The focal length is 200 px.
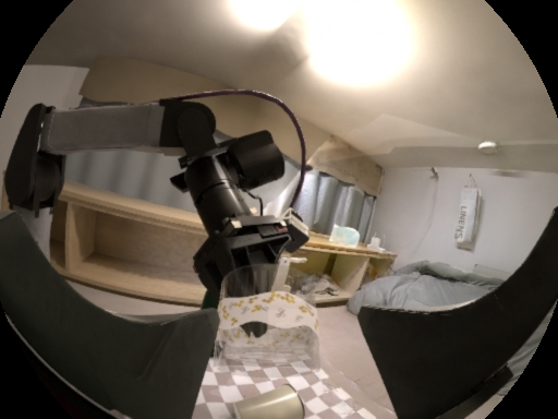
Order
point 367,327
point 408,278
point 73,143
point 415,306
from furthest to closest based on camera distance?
point 408,278 > point 415,306 > point 73,143 > point 367,327

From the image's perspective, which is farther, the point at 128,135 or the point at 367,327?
the point at 128,135

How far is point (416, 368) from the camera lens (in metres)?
0.047

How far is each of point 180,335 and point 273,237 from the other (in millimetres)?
157

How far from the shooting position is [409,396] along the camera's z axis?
0.044 metres

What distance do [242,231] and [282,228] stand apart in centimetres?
5.1

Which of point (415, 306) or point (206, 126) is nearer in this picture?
point (206, 126)

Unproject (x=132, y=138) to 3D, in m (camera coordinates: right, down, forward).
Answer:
(-0.165, -0.080, 0.176)

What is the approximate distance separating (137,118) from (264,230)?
0.639 ft

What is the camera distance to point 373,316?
89mm

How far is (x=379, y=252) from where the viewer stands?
107.2 centimetres

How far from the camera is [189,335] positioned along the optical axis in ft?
0.221

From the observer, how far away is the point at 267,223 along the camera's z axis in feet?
0.692

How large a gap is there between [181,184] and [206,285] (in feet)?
0.439

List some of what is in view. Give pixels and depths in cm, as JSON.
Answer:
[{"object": "clear ribbed cup", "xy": [281, 334], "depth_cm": 9.4}]

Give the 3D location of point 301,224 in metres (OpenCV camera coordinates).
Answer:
(0.031, 0.020, 0.277)

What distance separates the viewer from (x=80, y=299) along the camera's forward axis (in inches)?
0.92

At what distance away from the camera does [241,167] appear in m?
0.239
